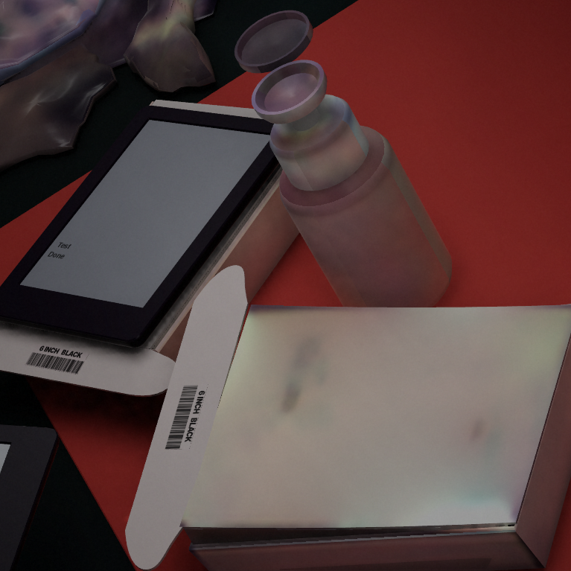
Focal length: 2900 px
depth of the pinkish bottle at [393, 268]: 4.6 ft.
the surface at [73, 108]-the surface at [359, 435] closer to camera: The surface at [359, 435].
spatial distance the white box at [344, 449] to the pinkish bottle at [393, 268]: 0.4 ft.
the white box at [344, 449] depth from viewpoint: 4.4 ft.
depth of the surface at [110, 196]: 5.1 ft.
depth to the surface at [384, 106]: 5.2 ft.
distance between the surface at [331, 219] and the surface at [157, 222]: 0.5 ft.
